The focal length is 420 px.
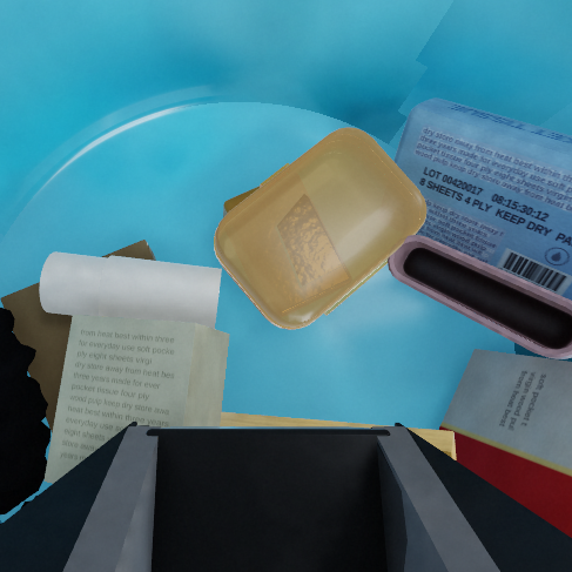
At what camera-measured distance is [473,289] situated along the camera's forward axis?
0.420 ft

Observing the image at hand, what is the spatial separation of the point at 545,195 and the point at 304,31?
0.323 ft

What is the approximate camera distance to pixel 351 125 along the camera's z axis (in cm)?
18.6

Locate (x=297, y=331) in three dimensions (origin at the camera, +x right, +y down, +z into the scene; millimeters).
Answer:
(3, 19, 170)

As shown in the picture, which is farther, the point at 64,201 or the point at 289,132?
the point at 289,132

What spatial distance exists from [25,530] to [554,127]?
0.18 m

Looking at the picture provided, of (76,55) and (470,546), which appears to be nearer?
(470,546)

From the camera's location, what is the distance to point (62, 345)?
13.6 centimetres

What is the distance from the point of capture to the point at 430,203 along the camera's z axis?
0.514 ft

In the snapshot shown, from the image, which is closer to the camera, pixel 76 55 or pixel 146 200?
pixel 76 55

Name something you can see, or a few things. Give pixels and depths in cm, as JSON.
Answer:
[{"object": "amber plastic case", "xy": [310, 262], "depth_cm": 12.8}, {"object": "pink pouch", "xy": [449, 270], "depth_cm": 13.2}]

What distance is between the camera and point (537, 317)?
11.9cm

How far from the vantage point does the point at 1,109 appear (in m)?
0.13

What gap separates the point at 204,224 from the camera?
0.17m

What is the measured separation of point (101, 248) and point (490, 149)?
0.463 ft

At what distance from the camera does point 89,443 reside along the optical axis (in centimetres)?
10.6

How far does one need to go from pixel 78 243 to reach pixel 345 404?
0.410 ft

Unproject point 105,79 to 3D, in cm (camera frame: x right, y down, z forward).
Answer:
(-6.8, -7.7, 15.1)
